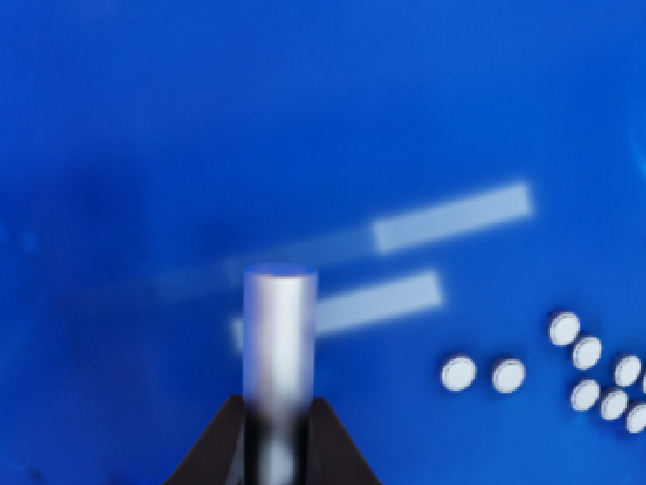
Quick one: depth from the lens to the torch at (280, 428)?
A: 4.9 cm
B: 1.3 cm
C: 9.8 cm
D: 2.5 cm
C: 9.8 cm
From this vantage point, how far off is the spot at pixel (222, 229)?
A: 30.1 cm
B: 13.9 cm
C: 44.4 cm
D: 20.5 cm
B: 13.9 cm
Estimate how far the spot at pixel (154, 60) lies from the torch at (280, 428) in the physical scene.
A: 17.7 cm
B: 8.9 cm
B: 8.9 cm
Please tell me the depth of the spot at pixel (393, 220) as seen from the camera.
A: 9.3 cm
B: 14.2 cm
B: 14.2 cm
